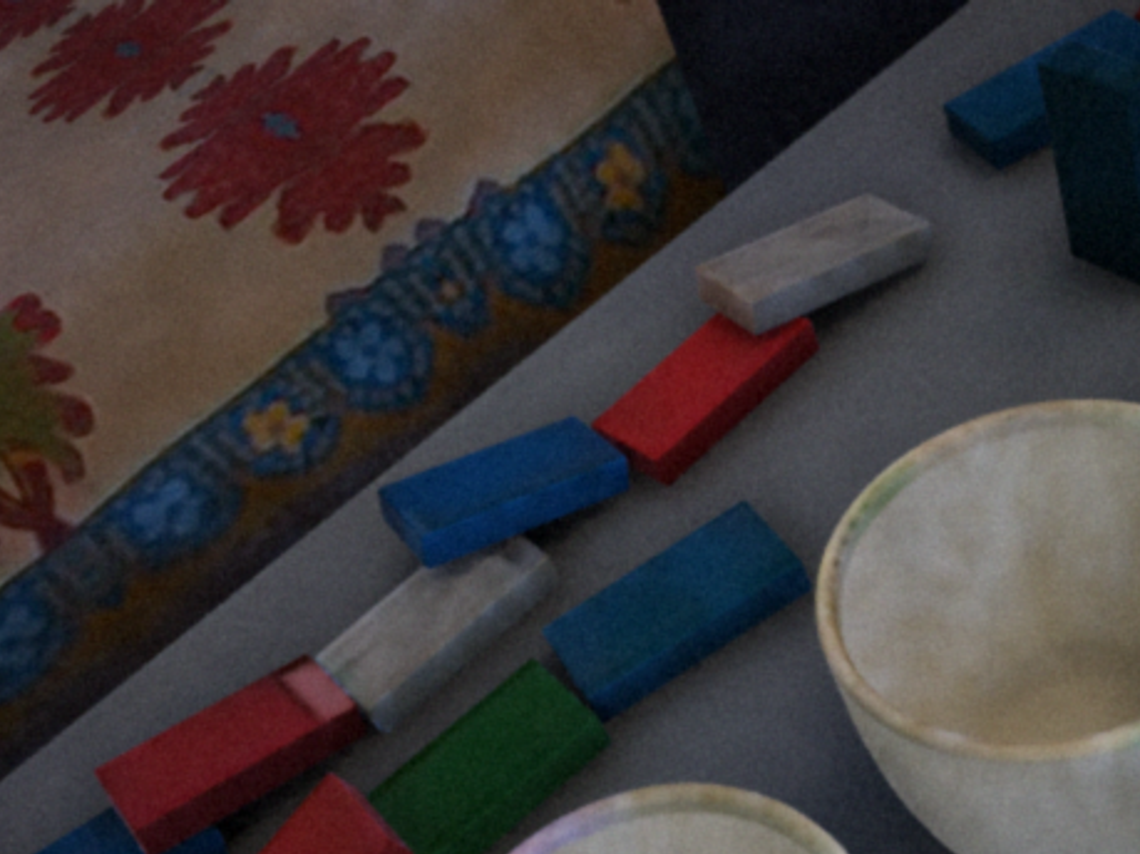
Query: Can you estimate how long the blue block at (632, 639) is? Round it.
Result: 4 centimetres
